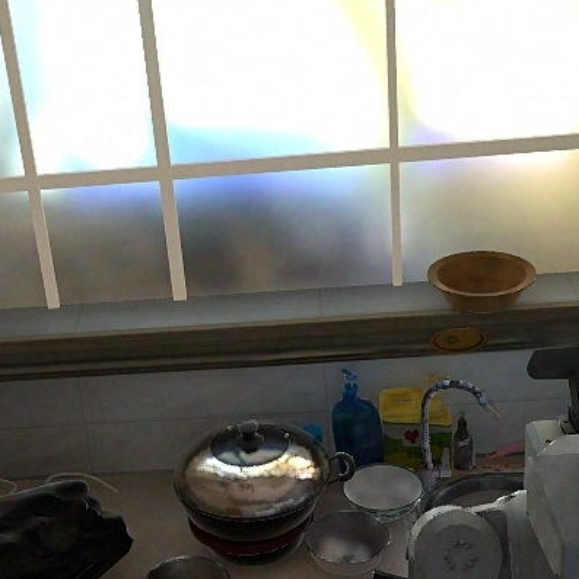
<question>Camera-to-orange-brown bowl near (487, 280) range (centimeters)?</question>
<answer>287</answer>
<question>what is distance of the surface at (63, 483) to the camera
In centimeters, please.</question>
<answer>272</answer>
<question>What's the distance from my viewpoint to the surface at (257, 534) (centimeters)?</question>
<answer>249</answer>
<question>Depth estimate for the large steel domed lid near (212, 467), please. In centimeters, please.</question>
<answer>252</answer>
<question>How far do you reckon the black pot near (270, 544) is from the large steel domed lid near (212, 467) (centimeters)?</question>
<answer>21</answer>
<question>Based on this photo, what's the distance between the surface at (257, 534) and the orange-brown bowl near (487, 280) (centimeters)?</question>
<answer>85</answer>
<question>is the camera less than 400 cm away from the black pot near (270, 544)</question>
<answer>Yes.</answer>
